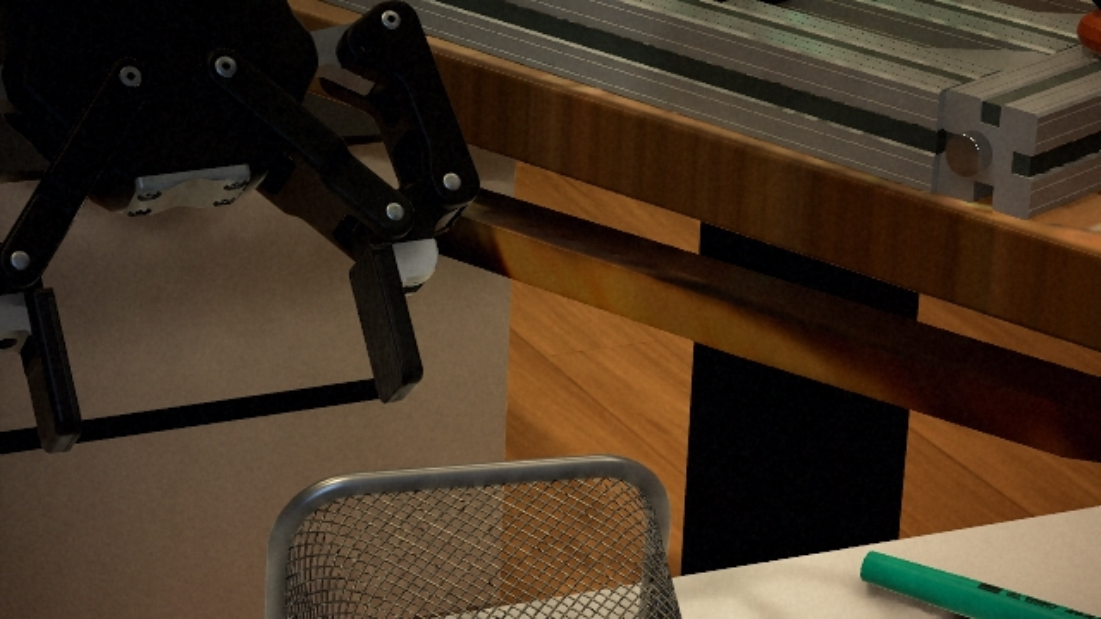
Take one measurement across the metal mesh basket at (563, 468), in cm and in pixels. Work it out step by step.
True size ≈ 9.7 cm
Edges: (268, 536), (669, 536)
Size in pixels = 669 − 268 = 401 px
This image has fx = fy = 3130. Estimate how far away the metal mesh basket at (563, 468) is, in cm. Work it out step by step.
Depth = focal length × true size ÷ size in pixels = 3130 × 9.7 ÷ 401 = 75.7 cm
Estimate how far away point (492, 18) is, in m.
1.27
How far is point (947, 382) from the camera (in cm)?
115.8
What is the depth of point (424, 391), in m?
2.27
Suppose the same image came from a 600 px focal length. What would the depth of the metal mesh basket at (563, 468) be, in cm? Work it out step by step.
Depth = focal length × true size ÷ size in pixels = 600 × 9.7 ÷ 401 = 14.5 cm
